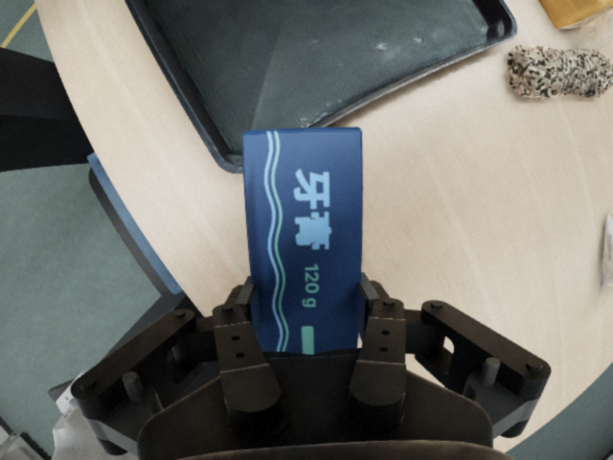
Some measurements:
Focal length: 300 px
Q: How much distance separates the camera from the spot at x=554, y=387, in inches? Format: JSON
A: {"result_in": 11.9}
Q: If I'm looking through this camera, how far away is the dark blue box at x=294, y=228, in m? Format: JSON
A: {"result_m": 0.131}
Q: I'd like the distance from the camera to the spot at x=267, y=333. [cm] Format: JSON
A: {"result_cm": 14.4}
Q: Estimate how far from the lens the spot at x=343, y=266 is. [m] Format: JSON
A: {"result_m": 0.135}
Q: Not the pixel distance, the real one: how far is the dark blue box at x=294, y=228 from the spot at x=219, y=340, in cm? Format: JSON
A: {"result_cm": 6.4}
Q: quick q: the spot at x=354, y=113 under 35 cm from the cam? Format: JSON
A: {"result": true}
